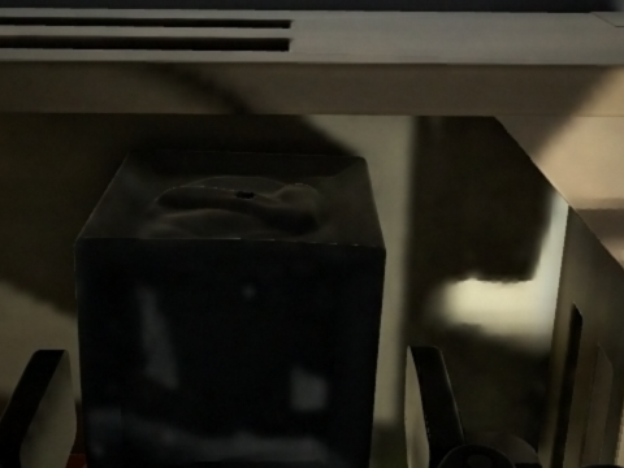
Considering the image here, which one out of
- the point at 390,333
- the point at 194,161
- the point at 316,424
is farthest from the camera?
the point at 390,333

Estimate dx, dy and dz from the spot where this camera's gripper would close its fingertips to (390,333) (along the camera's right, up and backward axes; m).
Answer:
(0.035, 0.006, -0.025)

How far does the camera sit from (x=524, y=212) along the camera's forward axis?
8.55 inches

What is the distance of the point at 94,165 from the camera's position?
0.211m

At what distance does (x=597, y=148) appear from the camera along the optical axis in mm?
160

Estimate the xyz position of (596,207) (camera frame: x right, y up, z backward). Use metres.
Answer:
(0.049, 0.005, -0.164)

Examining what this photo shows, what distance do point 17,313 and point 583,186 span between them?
0.448 ft

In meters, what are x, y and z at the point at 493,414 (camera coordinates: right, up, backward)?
(0.046, -0.046, -0.238)

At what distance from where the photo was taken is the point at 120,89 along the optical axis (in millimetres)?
154

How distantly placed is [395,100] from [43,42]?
0.066 meters

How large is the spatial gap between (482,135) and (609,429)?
0.068m

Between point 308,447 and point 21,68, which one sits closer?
point 21,68

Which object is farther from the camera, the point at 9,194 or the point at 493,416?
the point at 493,416

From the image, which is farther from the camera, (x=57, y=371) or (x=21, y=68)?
(x=57, y=371)

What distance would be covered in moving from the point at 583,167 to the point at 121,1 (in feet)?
0.344

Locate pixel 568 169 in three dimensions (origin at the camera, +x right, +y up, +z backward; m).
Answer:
(0.044, 0.011, -0.161)

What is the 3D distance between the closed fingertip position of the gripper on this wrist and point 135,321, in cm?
4.3

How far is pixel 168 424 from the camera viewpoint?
0.174 metres

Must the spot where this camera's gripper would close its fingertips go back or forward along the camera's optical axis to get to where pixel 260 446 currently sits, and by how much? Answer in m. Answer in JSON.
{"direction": "back", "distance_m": 0.027}

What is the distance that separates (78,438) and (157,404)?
7.7 cm

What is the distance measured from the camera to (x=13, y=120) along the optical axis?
0.207m

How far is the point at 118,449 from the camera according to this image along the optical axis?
177 millimetres

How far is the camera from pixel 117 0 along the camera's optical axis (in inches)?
7.97

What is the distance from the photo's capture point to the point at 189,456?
17.8cm

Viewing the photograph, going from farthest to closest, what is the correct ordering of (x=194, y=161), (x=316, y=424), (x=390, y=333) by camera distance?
(x=390, y=333) → (x=194, y=161) → (x=316, y=424)

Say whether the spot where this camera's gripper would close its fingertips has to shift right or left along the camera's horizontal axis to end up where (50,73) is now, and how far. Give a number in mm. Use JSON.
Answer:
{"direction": "left", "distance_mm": 27}

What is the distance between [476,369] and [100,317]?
0.347 feet
